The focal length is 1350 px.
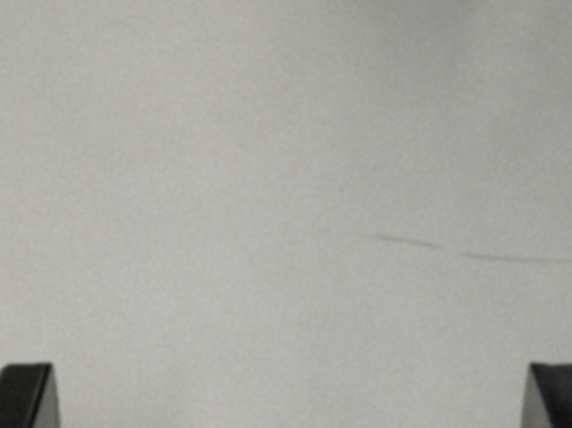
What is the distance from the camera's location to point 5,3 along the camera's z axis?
11.58 inches

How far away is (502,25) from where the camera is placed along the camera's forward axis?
298 mm

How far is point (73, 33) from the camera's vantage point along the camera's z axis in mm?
296

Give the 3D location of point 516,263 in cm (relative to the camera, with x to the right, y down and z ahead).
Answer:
(5.3, 1.1, 30.9)

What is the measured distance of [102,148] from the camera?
301mm

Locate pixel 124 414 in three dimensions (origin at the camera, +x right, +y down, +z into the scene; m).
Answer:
(-0.038, 0.047, 0.313)

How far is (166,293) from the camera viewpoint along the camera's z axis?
0.31 m

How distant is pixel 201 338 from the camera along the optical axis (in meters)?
0.31

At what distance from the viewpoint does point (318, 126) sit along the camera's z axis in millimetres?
301

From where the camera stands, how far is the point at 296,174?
303 millimetres

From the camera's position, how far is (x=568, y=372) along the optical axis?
0.18 metres
